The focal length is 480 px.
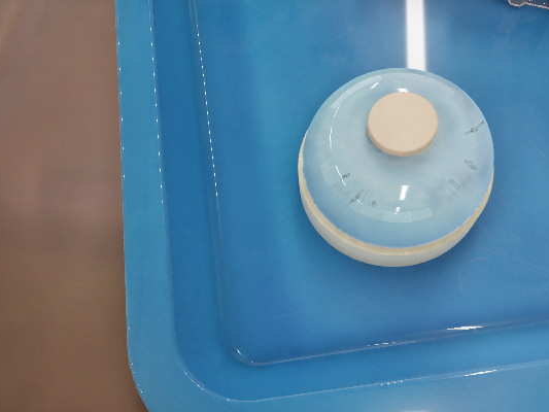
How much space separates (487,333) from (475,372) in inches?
1.18

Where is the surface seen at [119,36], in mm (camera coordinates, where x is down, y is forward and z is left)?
(-67, 186, 61)

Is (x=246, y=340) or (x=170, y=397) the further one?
(x=246, y=340)

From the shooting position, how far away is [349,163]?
0.14 metres

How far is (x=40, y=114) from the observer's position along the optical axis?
0.22m

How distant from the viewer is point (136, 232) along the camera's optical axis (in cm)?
15.8

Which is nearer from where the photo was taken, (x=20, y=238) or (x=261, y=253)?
(x=261, y=253)

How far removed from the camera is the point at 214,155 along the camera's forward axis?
194mm

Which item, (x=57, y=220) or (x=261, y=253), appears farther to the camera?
(x=57, y=220)

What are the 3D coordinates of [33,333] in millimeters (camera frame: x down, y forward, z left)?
(50, 184, 95)

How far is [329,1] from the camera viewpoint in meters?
0.21

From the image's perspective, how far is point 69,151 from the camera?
0.21 metres

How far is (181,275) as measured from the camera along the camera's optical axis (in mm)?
157

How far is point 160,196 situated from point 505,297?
0.12 metres

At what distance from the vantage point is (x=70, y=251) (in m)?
0.19
